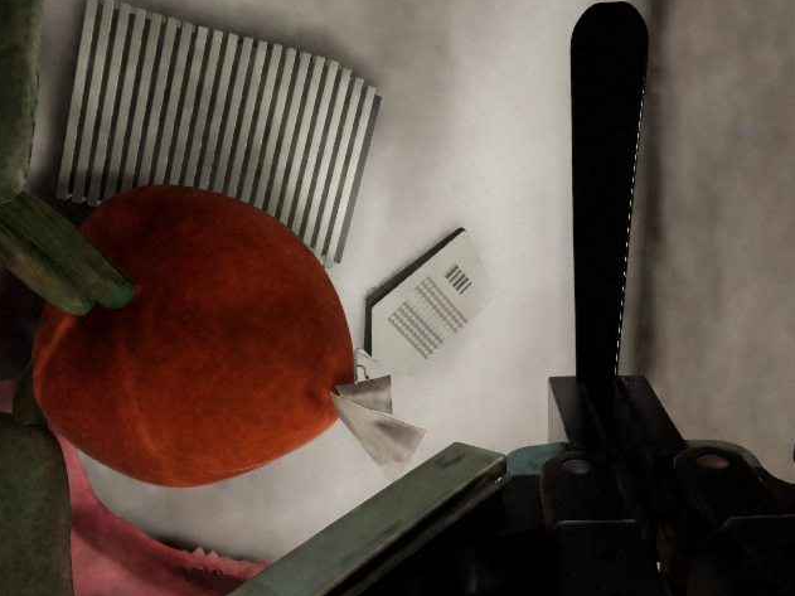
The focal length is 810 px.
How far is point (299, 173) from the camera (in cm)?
24.2
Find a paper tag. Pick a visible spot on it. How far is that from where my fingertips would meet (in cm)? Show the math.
Where the fingertips would meet: at (596, 418), depth ≈ 17.4 cm
Paper tag: at (396, 315), depth ≈ 26.8 cm
Ahead = object depth - fingertip depth = 26.8 - 17.4 = 9.4 cm
Right of the fingertips ≈ -5.0 cm
Down from the fingertips ≈ -2.6 cm
Total distance = √(ahead² + right² + down²) = √(9.4² + (-5.0)² + (-2.6)²) = 11.0 cm
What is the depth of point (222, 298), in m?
0.18
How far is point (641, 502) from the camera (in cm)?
14.5
